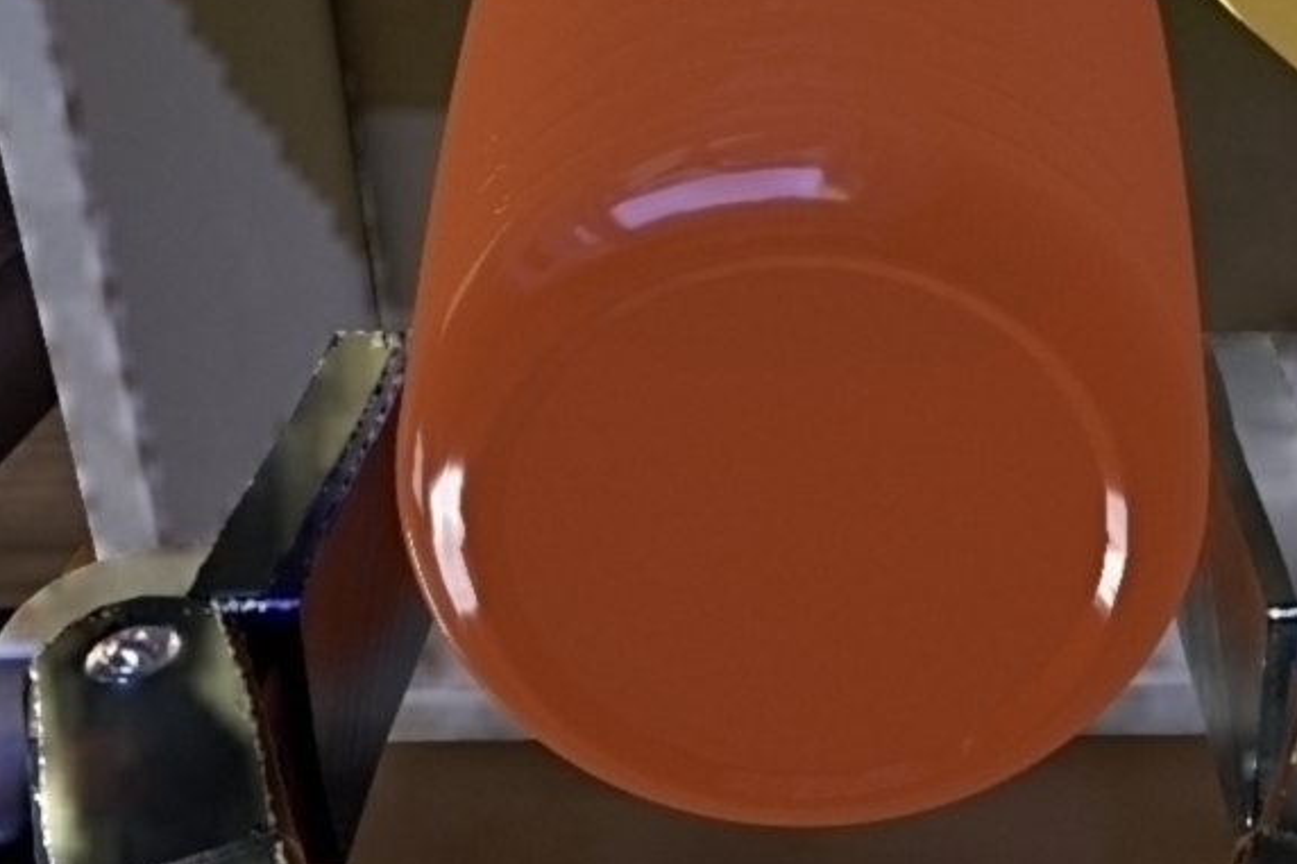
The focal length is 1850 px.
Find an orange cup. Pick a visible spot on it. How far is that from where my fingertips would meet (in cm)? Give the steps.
Where the fingertips would meet: pixel (810, 405), depth ≈ 15.3 cm
Orange cup: pixel (740, 159), depth ≈ 11.7 cm
Ahead = object depth − fingertip depth = 11.7 − 15.3 = -3.6 cm
Right of the fingertips ≈ -0.3 cm
Down from the fingertips ≈ -1.8 cm
Total distance = √(ahead² + right² + down²) = √((-3.6)² + (-0.3)² + (-1.8)²) = 4.0 cm
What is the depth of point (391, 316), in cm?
29.9
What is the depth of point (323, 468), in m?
0.12
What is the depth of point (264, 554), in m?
0.12
